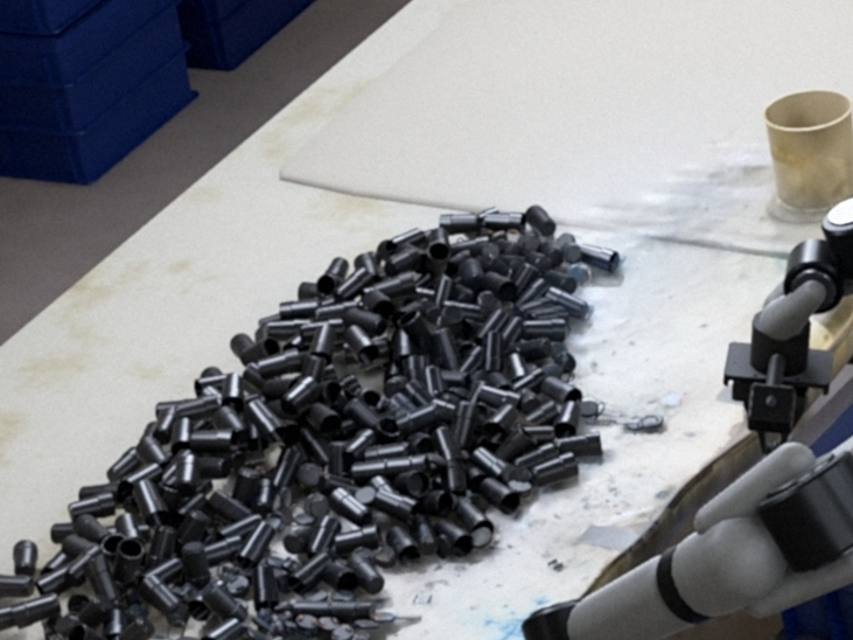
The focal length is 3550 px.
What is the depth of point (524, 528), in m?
3.46
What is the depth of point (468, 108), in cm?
430.3
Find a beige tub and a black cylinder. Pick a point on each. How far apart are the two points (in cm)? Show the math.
Beige tub: at (811, 117), depth ≈ 398.1 cm
Black cylinder: at (218, 431), depth ≈ 354.0 cm
Gap in the image plane ≈ 70.6 cm
Depth gap = 398.1 - 354.0 = 44.1 cm
Total distance = √(gap in the image plane² + depth gap²) = √(70.6² + 44.1²) = 83.2 cm
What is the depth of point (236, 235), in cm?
411.3
